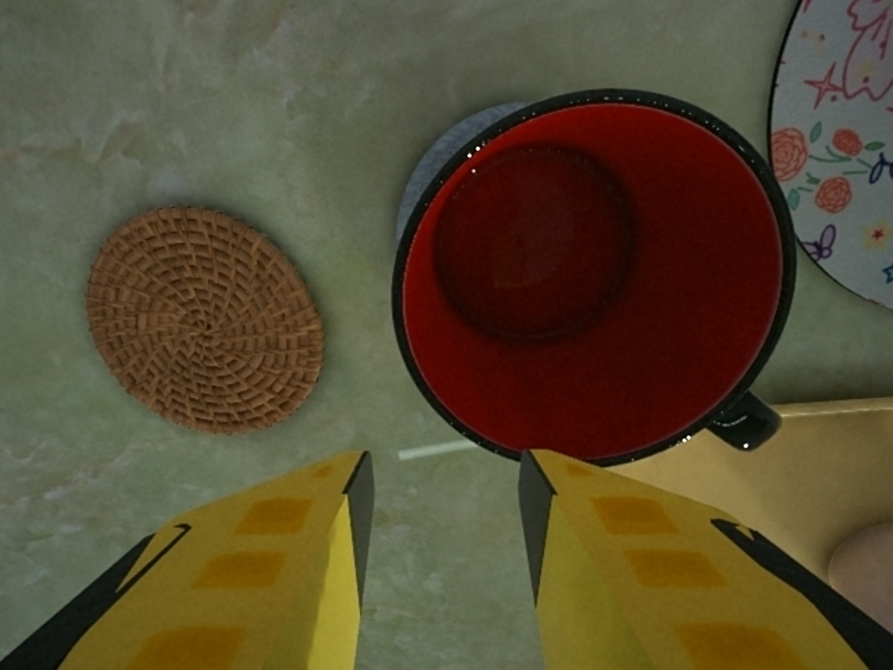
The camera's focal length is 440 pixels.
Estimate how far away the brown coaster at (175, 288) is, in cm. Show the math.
True span ≈ 10.7 cm
Edges: (114, 231), (295, 411)
Span in the image = √((295 - 114)² + (411 - 231)²) = 255 px
Distance = focal length · true span / span in the image = 440 · 10.7 / 255 = 18.5 cm
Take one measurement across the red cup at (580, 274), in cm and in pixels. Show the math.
True span ≈ 8.7 cm
Edges: (393, 262), (795, 289)
Span in the image = √((795 - 393)² + (289 - 262)²) = 403 px
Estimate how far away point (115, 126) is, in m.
0.177
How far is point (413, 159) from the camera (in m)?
0.177
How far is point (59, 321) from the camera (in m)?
0.207
